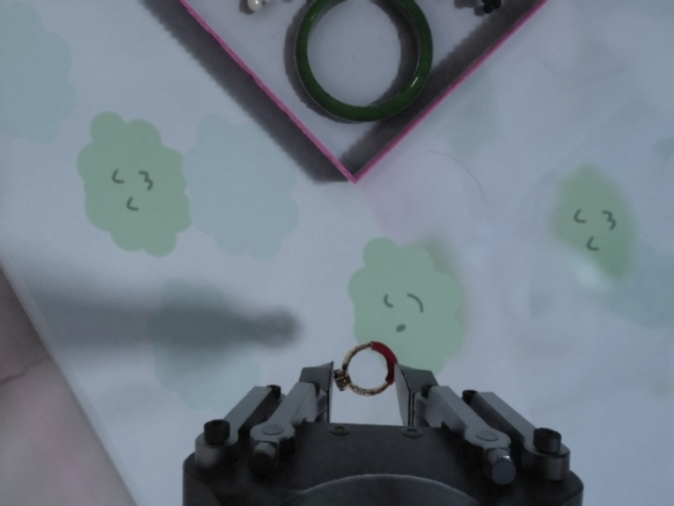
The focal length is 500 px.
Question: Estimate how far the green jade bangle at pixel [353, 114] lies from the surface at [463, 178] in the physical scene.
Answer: 7.4 cm

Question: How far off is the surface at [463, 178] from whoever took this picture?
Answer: 28.9 cm

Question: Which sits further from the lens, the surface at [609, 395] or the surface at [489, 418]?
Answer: the surface at [609, 395]

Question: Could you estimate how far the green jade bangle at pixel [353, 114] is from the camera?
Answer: 27.3 cm

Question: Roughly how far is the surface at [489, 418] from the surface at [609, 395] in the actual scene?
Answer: 20.4 cm

